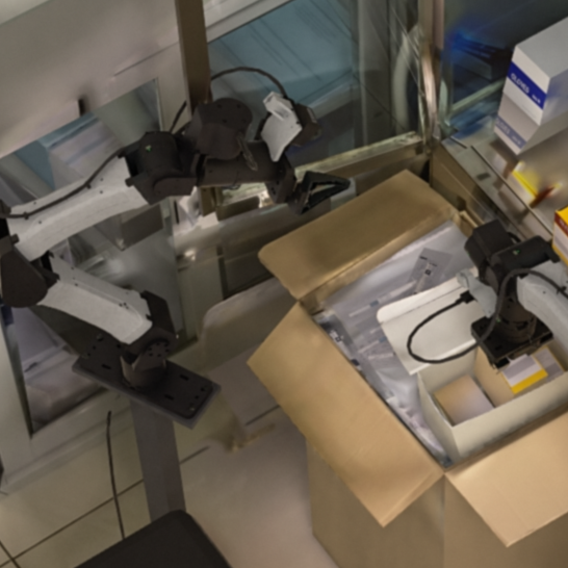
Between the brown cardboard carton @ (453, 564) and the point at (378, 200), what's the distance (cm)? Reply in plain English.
Measured in 3D, the distance from the brown cardboard carton @ (453, 564) to the point at (378, 200) is 56 cm.
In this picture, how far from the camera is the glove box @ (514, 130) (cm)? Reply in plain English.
The glove box @ (514, 130) sits 350 cm from the camera.
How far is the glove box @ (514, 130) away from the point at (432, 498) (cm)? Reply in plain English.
Measured point to point, the glove box @ (514, 130) and the point at (432, 498) are 57 cm apart.
